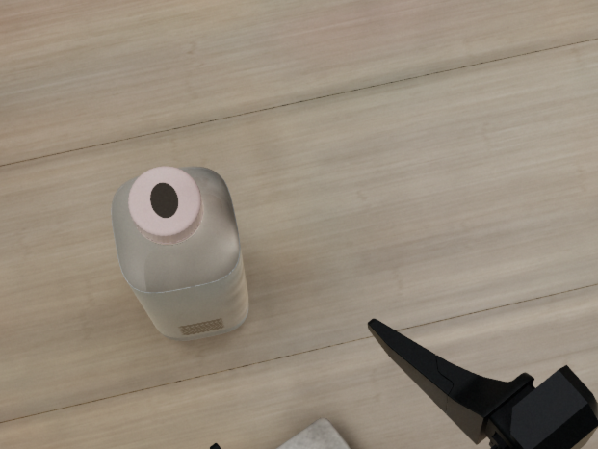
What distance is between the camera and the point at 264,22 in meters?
0.780

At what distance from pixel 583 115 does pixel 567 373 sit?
0.957 feet

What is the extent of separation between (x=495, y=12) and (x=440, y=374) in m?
0.326

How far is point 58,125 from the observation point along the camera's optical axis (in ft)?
2.501

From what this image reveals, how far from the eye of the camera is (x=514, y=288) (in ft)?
2.428

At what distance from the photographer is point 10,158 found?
0.757 metres

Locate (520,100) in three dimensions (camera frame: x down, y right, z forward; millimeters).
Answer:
(-78, 139, 769)

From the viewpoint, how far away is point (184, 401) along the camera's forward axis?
722mm

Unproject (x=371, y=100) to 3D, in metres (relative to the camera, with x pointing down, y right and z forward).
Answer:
(-0.077, 0.045, 0.768)

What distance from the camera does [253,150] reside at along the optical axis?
0.759 metres

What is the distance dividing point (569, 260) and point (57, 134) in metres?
0.324

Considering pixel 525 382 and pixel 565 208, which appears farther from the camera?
pixel 565 208

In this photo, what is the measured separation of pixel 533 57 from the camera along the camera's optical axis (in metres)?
0.776

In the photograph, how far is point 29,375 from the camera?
0.725 metres

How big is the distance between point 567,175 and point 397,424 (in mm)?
187

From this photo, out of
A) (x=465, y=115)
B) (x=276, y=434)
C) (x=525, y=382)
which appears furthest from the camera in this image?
(x=465, y=115)

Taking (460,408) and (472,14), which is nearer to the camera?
(460,408)

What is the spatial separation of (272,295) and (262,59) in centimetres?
15.1

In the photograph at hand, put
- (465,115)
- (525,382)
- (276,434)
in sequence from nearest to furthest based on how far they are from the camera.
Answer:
(525,382) → (276,434) → (465,115)

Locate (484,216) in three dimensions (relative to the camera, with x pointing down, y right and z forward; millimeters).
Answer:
(-5, 114, 751)

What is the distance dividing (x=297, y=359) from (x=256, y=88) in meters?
0.172

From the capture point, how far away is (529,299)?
738 millimetres
